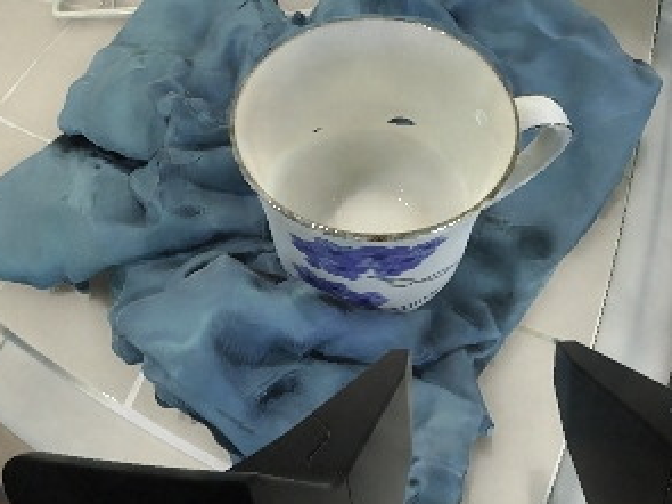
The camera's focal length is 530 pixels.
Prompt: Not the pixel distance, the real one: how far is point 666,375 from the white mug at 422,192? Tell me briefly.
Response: Around 0.154 m.

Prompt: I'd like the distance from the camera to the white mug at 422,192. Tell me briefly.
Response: 0.249 m.

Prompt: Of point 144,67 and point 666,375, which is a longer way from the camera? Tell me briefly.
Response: That would be point 144,67.

